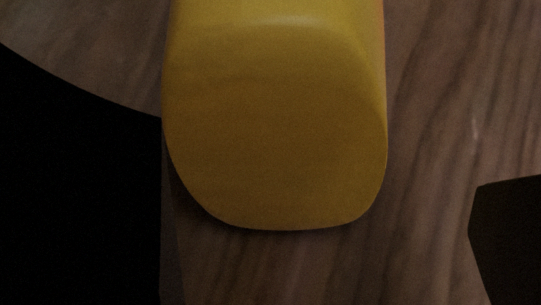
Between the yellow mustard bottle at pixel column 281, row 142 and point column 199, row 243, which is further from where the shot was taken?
point column 199, row 243
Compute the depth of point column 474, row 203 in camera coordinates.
122 mm
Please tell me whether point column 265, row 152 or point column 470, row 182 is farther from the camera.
point column 470, row 182
